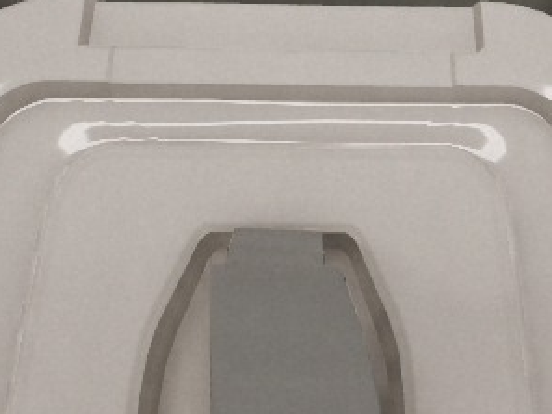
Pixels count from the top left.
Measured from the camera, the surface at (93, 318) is 0.13 metres away.
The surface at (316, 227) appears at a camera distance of 0.13 metres.
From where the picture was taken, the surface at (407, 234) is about 0.12 metres away.
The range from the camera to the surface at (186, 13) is 0.14 metres.
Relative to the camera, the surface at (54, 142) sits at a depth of 0.14 metres.
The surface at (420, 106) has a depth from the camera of 0.14 metres.
